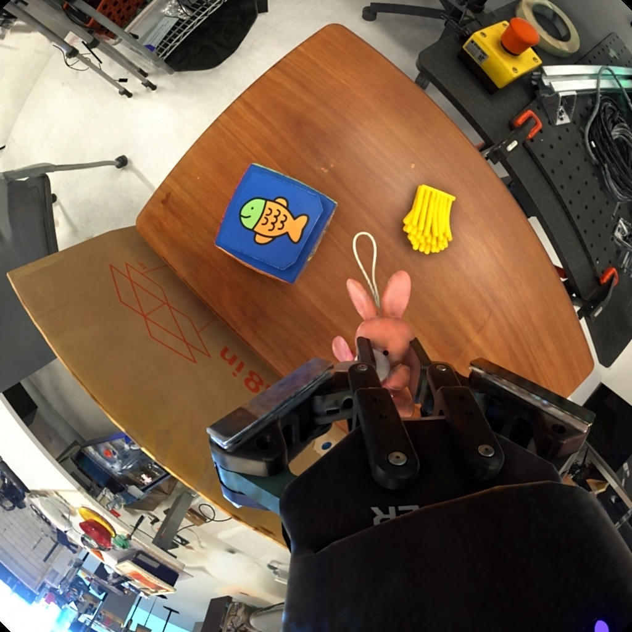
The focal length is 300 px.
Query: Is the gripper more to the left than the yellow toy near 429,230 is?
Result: yes
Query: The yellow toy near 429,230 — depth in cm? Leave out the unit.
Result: 27.3
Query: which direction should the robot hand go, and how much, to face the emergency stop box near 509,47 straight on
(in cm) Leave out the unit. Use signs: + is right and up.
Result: [+16.9, +29.9]
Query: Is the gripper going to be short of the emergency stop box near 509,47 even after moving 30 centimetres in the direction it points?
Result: no
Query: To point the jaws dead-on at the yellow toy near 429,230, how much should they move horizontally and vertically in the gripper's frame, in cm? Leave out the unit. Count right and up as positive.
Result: [+6.2, +6.6]
